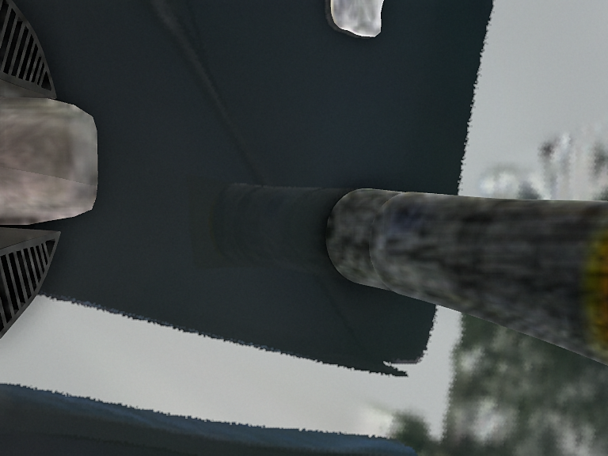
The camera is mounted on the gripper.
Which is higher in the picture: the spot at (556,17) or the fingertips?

The spot at (556,17)

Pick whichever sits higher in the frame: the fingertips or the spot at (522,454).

The fingertips

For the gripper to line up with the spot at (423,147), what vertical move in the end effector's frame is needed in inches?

Up by 0.3 inches

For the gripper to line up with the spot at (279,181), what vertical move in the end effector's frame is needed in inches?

Down by 0.2 inches

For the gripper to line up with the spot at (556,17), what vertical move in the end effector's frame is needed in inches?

Up by 2.6 inches

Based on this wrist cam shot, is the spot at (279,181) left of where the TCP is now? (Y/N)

N

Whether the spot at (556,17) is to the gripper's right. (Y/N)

Y

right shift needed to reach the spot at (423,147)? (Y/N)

Y

